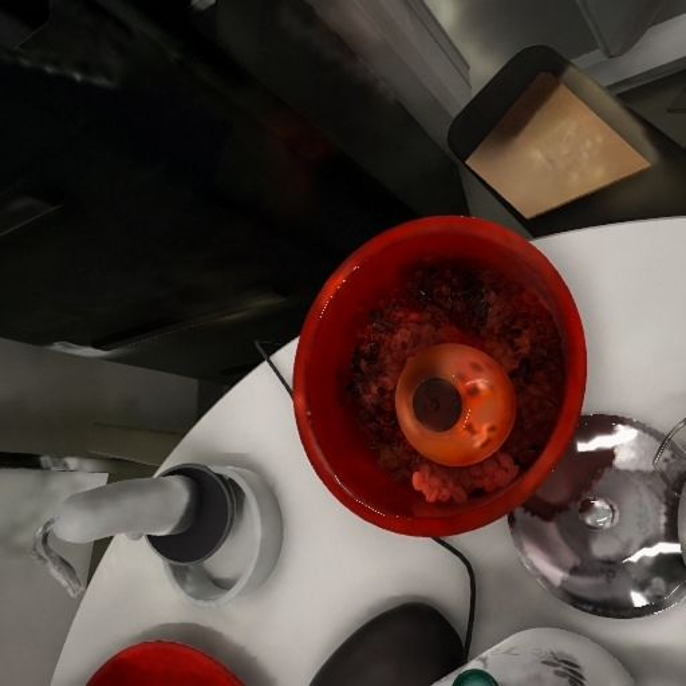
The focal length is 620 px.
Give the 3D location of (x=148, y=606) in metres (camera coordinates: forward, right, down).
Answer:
(0.465, -0.147, 0.198)

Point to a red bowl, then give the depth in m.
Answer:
(311, 395), 0.355 m

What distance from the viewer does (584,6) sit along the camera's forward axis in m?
0.43

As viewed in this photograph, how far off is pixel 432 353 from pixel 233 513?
190 mm

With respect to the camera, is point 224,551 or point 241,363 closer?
point 224,551

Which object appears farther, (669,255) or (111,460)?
(111,460)

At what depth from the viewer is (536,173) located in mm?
414

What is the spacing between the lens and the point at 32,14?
400mm

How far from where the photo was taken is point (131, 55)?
532mm

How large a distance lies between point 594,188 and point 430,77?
0.76 meters

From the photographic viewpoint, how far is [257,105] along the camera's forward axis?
0.65 meters

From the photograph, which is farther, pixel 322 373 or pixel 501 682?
pixel 322 373

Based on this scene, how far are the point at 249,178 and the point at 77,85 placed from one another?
0.20m

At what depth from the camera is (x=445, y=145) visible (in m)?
1.21

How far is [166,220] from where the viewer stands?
633 mm

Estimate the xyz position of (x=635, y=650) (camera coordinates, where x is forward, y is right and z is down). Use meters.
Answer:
(0.284, 0.135, 0.141)

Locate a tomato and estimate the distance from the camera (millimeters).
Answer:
(461,398), 293 millimeters

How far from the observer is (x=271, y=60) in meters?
0.67

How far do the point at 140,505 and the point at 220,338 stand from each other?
69.0 cm
